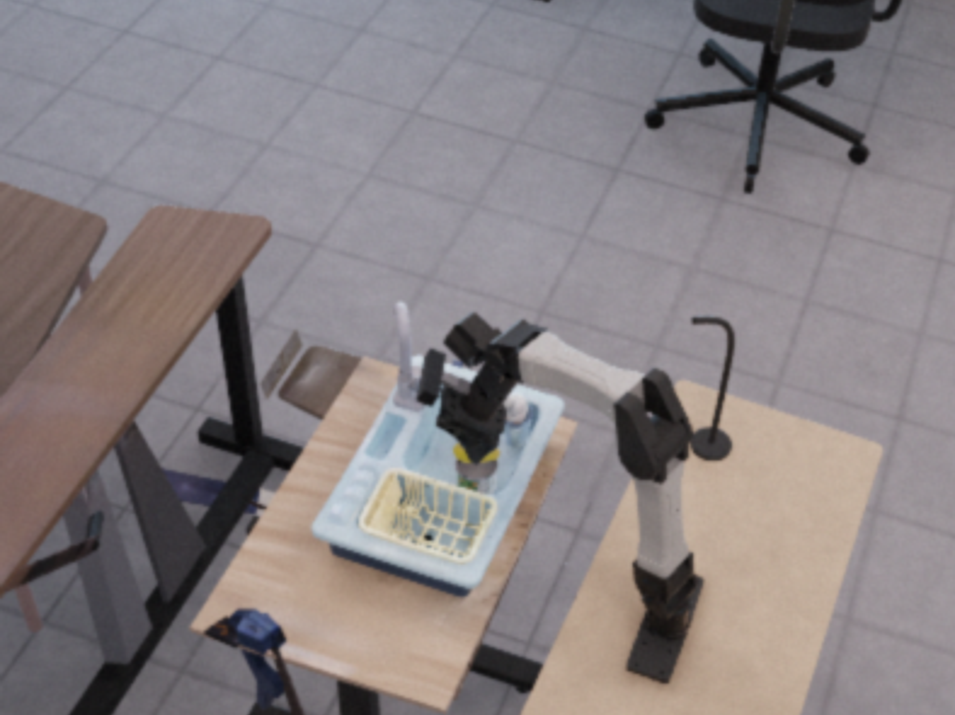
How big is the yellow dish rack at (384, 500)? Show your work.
Physical span ≈ 18.7 cm
Opposite edges: (371, 496), (484, 534)
Span in pixels = √((484 - 371)² + (534 - 496)²) = 119 px
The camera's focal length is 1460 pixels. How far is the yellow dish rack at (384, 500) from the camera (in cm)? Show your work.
Depth = focal length · physical span / span in pixels = 1460 · 18.7 / 119 = 229.4 cm
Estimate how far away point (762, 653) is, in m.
2.226
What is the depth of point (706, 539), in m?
2.365
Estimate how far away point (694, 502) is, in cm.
241.4
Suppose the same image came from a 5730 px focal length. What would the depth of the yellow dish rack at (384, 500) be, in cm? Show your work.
Depth = focal length · physical span / span in pixels = 5730 · 18.7 / 119 = 900.4 cm
